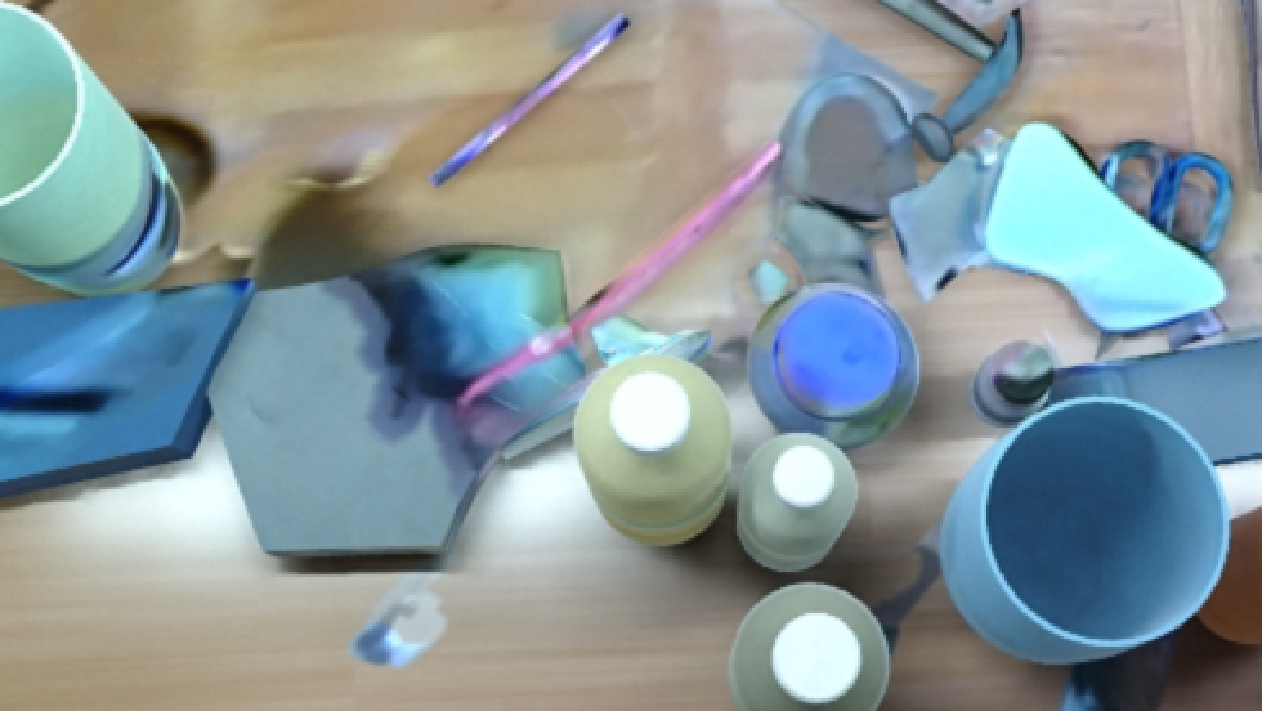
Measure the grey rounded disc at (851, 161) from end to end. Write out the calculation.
True size ≈ 10.1 cm
Endpoints: (851, 72), (851, 220)
Apparent size = 220 − 72 = 148 px
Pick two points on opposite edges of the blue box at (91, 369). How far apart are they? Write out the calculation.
True size ≈ 10.9 cm
Endpoints: (83, 298), (104, 476)
Apparent size = √((104 − 83)² + (476 − 298)²) = 179 px
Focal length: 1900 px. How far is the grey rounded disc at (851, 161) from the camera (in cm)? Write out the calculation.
Depth = focal length × true size ÷ apparent size = 1900 × 10.1 ÷ 148 = 129.7 cm
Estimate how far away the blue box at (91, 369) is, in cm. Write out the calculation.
Depth = focal length × true size ÷ apparent size = 1900 × 10.9 ÷ 179 = 115.7 cm
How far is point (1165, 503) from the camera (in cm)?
108.9
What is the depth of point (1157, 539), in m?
1.121
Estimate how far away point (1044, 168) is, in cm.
123.4
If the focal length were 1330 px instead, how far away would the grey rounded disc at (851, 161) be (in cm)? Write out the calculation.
Depth = focal length × true size ÷ apparent size = 1330 × 10.1 ÷ 148 = 90.8 cm
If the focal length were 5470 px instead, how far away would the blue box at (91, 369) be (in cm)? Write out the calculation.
Depth = focal length × true size ÷ apparent size = 5470 × 10.9 ÷ 179 = 333.1 cm
